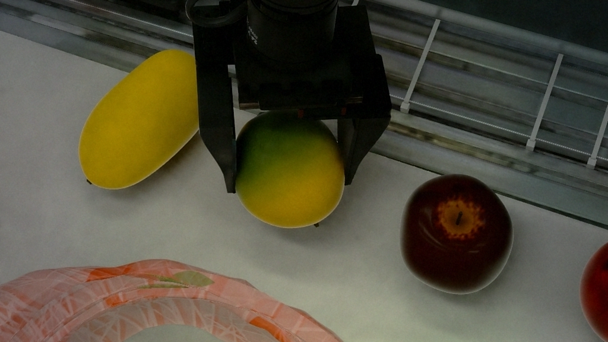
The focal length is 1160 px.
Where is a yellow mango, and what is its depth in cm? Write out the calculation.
Location: (163, 87)
Edges: (113, 87), (172, 156)
Span in pixels = √((172 − 113)² + (156 − 87)²) = 91 px
Physical span ≈ 6.7 cm
Depth = focal length × physical span ÷ span in pixels = 1160 × 6.7 ÷ 91 = 85.4 cm
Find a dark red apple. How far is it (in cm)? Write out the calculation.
Location: (437, 230)
Edges: (437, 289), (474, 177)
Span in pixels = √((474 − 437)² + (289 − 177)²) = 118 px
Physical span ≈ 7.9 cm
Depth = focal length × physical span ÷ span in pixels = 1160 × 7.9 ÷ 118 = 77.7 cm
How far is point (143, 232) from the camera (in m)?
0.868
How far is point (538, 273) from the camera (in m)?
0.828
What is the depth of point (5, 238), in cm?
87.6
